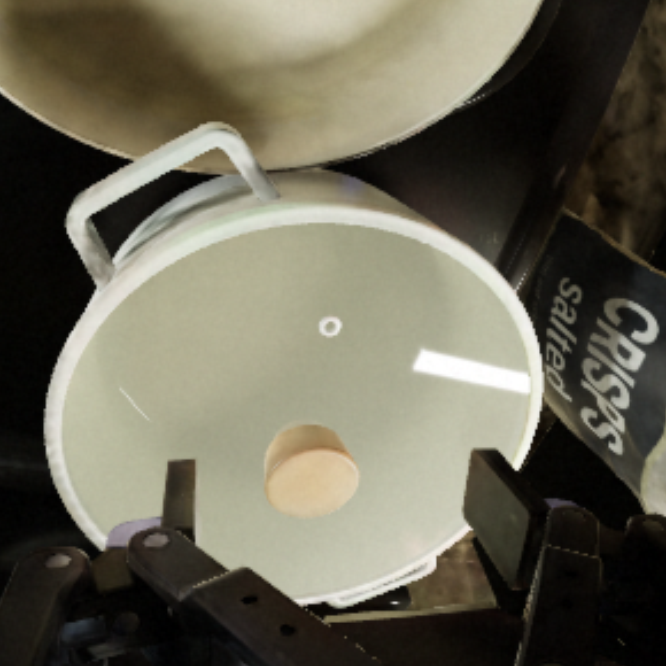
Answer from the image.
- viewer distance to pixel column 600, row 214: 48 centimetres
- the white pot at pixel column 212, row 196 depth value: 27 centimetres
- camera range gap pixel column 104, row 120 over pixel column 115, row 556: 17 centimetres
